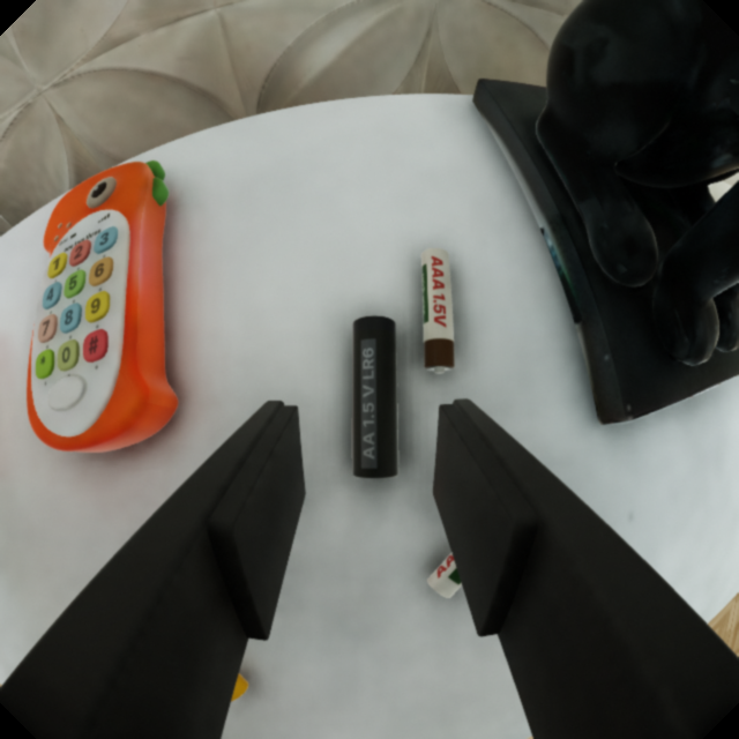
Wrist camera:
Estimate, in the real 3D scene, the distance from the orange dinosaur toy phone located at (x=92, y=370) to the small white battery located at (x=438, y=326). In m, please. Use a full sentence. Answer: The orange dinosaur toy phone located at (x=92, y=370) and the small white battery located at (x=438, y=326) sit about 0.117 m from each other.
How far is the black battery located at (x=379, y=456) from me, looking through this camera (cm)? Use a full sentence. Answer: The black battery located at (x=379, y=456) sits 9.5 cm from the camera.
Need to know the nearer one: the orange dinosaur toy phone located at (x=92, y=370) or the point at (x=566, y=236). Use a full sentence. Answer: Between the orange dinosaur toy phone located at (x=92, y=370) and the point at (x=566, y=236), the lens is nearest to the orange dinosaur toy phone located at (x=92, y=370).
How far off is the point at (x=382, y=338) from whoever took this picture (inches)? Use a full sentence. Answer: From the viewpoint of this photo, the point at (x=382, y=338) is 4.0 in away.
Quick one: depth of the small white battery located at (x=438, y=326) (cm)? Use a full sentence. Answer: The small white battery located at (x=438, y=326) lies at roughly 10.8 cm from the camera.
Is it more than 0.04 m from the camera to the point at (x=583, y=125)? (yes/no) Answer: yes
